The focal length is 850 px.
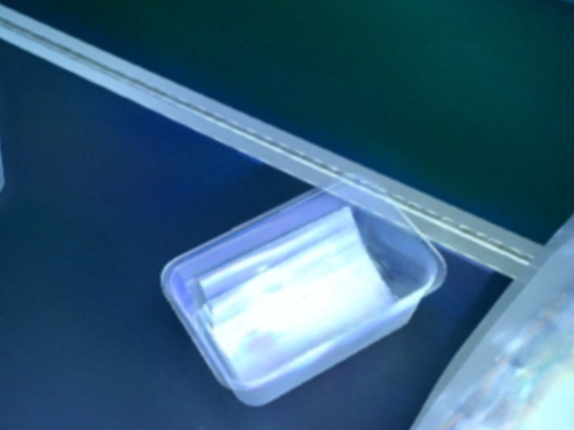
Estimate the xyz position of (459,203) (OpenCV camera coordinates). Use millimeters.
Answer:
(140, -10, 696)

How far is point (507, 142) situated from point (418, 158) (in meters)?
0.08

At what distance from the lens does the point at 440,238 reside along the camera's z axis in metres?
0.66

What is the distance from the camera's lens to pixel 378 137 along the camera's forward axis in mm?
742

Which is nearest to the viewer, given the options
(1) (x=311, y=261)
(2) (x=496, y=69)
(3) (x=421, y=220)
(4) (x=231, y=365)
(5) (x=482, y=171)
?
(4) (x=231, y=365)

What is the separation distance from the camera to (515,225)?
68.0 centimetres

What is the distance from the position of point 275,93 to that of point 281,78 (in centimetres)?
2.0

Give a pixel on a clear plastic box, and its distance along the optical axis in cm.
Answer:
(370, 212), 62.1 cm

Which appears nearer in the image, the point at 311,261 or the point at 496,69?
the point at 311,261

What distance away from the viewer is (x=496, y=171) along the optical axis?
0.71m

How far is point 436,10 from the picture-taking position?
33.15 inches

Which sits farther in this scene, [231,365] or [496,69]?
[496,69]

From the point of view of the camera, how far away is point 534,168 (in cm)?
71.5

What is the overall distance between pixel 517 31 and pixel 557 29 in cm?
3.7

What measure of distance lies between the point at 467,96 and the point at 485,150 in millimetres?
65

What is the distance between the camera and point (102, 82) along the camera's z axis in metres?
0.78

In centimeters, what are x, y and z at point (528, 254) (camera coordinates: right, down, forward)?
(18.0, 2.9, 64.6)

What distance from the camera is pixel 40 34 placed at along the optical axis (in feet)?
2.70
